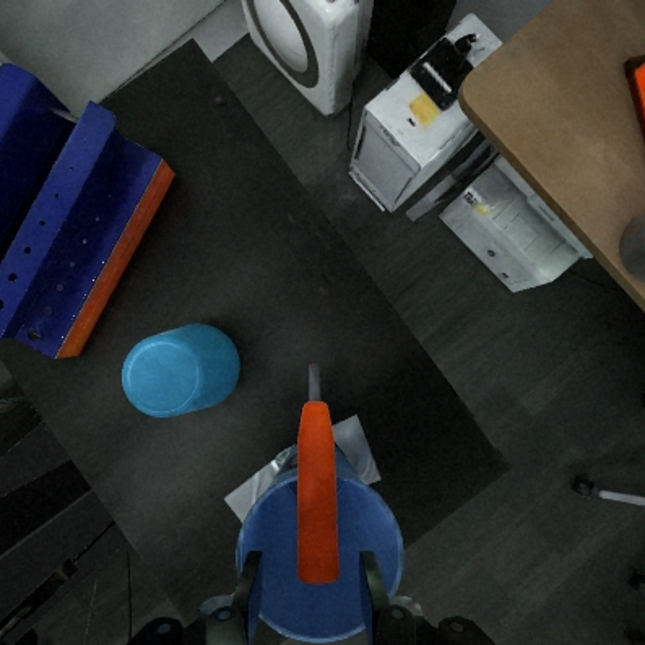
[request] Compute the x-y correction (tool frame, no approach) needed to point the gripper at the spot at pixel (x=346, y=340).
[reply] About 1.3 in to the right and 4.2 in up.
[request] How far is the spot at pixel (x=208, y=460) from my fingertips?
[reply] approx 7.3 in
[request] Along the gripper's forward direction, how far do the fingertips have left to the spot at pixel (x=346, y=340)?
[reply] Approx. 6.3 in.
